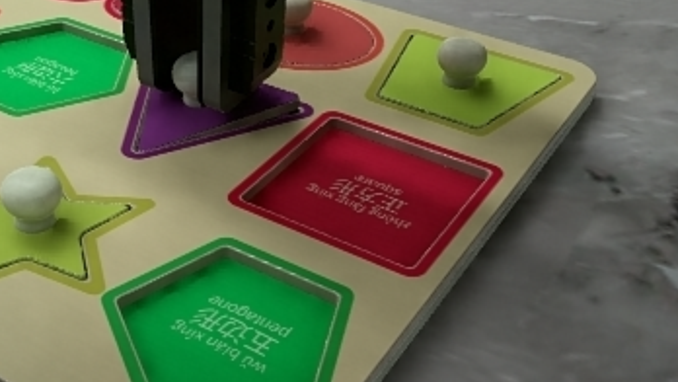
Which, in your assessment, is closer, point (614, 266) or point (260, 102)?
point (614, 266)

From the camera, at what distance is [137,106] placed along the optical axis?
261 mm

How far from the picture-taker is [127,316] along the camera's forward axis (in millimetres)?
202

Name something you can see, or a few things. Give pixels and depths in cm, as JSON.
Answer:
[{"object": "puzzle board", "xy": [236, 244], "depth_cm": 21.7}]

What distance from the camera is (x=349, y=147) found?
0.26 m

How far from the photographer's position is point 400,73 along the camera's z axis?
28.3cm

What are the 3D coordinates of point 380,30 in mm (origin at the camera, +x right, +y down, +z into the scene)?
(12, -48, 304)

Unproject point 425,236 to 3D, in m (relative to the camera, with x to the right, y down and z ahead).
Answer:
(0.019, 0.010, 0.230)

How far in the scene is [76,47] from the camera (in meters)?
0.29

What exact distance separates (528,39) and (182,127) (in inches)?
4.81

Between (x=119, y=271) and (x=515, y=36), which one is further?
(x=515, y=36)

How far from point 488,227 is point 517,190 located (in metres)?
0.02

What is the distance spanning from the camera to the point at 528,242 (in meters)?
0.24

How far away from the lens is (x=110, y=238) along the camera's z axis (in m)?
0.22

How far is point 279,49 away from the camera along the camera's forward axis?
0.25 m

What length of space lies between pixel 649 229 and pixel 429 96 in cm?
6.5

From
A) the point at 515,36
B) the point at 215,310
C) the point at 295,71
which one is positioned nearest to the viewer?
the point at 215,310
